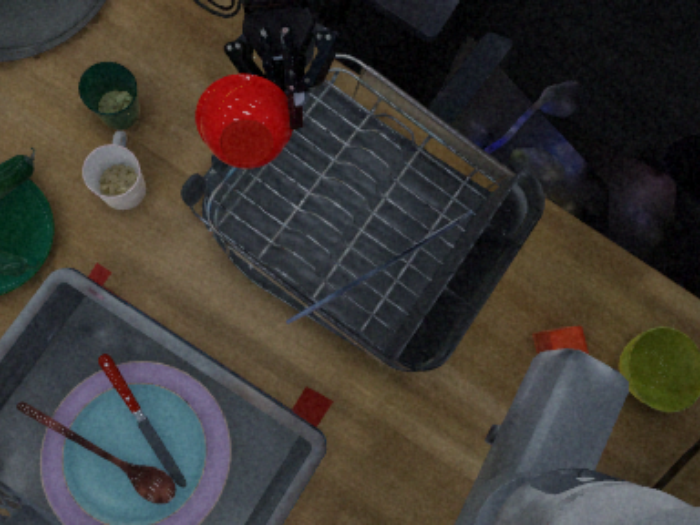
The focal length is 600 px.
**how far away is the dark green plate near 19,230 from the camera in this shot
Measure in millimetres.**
roughly 808 mm

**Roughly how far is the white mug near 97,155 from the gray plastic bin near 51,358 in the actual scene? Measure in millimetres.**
roughly 281 mm

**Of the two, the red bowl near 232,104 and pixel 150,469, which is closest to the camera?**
the red bowl near 232,104

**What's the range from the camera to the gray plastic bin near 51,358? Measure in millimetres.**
roughly 792 mm

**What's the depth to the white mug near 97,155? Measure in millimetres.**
roughly 779 mm

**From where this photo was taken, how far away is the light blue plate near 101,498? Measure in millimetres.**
roughly 772 mm

